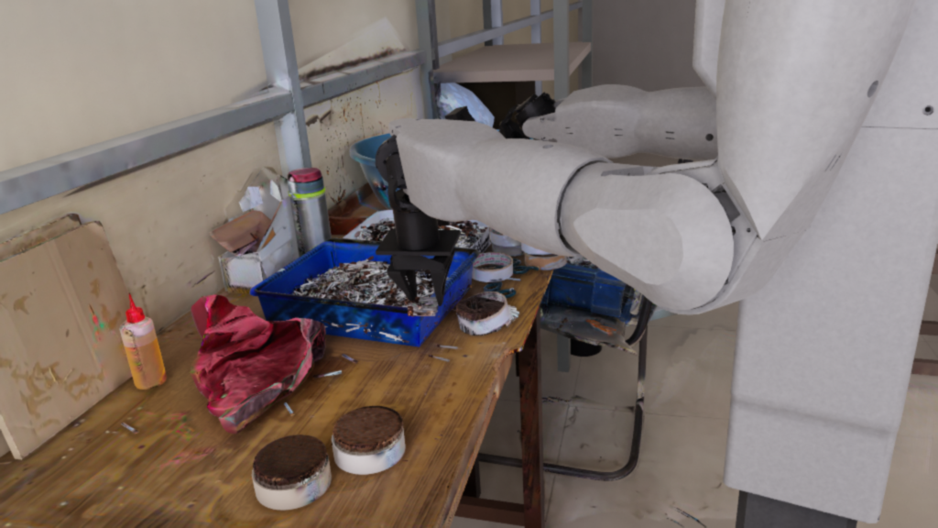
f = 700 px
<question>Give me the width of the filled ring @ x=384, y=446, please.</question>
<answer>8.4 centimetres.</answer>
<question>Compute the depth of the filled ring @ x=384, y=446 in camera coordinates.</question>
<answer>79.2 centimetres.</answer>
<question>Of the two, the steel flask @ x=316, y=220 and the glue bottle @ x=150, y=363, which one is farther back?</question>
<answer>The steel flask.</answer>
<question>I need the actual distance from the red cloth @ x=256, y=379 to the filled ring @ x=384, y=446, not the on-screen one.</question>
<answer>24.3 centimetres.</answer>
